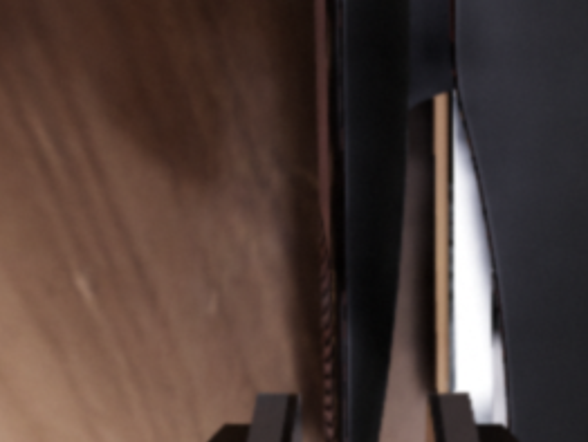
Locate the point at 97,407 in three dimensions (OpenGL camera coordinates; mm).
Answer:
(-43, -41, -253)

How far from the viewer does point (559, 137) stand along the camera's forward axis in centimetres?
19.1

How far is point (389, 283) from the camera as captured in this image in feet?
0.649

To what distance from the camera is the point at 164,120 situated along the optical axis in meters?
0.226

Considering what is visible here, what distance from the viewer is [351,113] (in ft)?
0.602

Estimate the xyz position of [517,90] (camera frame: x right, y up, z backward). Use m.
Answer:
(0.036, 0.021, -0.187)

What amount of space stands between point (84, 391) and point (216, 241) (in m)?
0.047

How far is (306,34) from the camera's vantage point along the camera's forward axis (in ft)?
0.714

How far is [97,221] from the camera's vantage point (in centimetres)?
23.5

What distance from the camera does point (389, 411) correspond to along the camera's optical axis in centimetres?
25.0

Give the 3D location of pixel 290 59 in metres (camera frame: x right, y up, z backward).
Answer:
(0.000, 0.030, -0.220)

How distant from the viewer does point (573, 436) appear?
0.215 m

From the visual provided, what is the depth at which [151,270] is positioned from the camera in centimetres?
23.9
